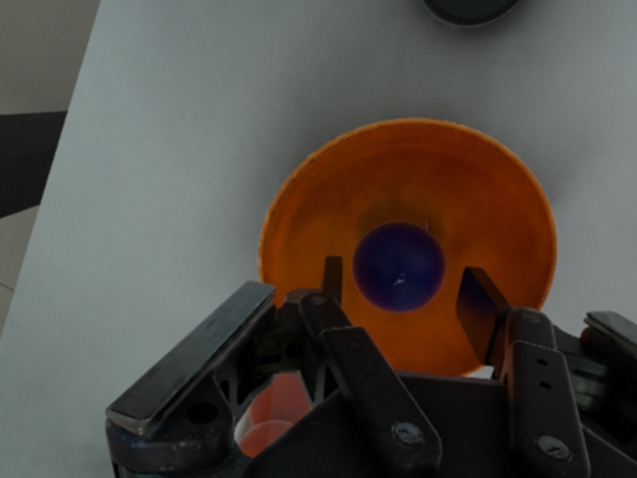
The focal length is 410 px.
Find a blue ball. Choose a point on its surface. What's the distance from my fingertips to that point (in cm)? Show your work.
Where the fingertips would meet: at (399, 279), depth ~ 17.1 cm
Blue ball: at (396, 254), depth ~ 16.9 cm
Ahead = object depth - fingertip depth = 16.9 - 17.1 = -0.2 cm
Right of the fingertips ~ -0.1 cm
Down from the fingertips ~ -1.1 cm
Straight-line distance = sqrt(ahead**2 + right**2 + down**2) = sqrt((-0.2)**2 + (-0.1)**2 + (-1.1)**2) = 1.1 cm
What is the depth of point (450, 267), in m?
0.200
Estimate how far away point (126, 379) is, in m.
0.264
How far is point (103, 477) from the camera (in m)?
0.302
